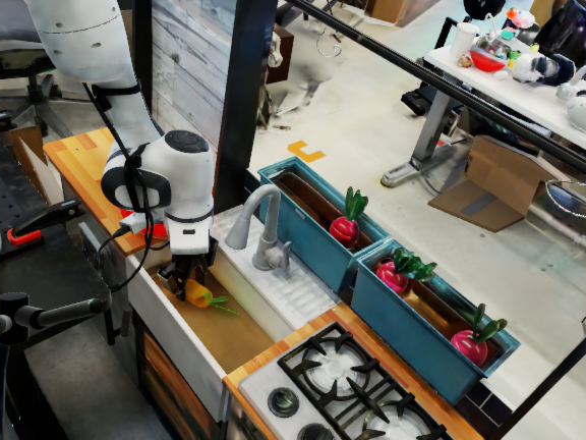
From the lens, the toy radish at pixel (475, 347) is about 75 cm away.
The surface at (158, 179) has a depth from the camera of 81 cm.
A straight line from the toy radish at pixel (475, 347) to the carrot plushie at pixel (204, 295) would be 52 cm long.
